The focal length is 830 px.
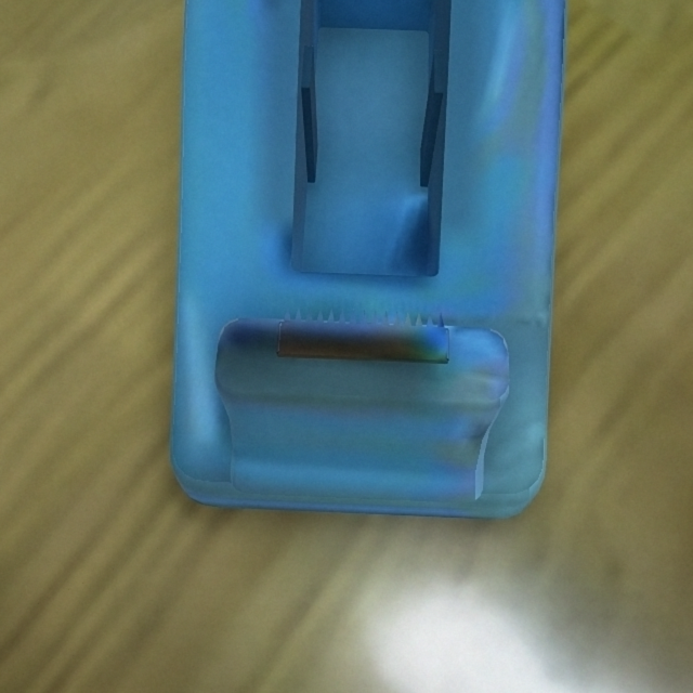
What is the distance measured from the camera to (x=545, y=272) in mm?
116

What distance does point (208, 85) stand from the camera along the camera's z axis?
114 millimetres

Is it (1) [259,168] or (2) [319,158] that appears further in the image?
(2) [319,158]

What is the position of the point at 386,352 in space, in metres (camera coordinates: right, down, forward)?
(0.004, 0.001, 0.090)

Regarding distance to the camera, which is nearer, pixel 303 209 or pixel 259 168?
pixel 259 168

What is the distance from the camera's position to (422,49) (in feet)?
0.504

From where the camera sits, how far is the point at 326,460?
107 mm

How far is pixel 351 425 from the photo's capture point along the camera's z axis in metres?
0.096

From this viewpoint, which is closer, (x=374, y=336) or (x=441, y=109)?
(x=374, y=336)

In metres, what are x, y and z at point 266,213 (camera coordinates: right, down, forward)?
(-0.011, -0.018, 0.115)

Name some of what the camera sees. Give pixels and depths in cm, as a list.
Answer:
- blue tape dispenser (332,300): 11.5 cm

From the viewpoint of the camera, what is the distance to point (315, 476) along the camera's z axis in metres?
0.110

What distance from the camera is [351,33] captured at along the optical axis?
15.5 centimetres

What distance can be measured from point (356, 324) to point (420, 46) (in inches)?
3.28

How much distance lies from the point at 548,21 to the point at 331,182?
45mm

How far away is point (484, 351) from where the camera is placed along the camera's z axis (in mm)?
91

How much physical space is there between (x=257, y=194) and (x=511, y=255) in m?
0.036
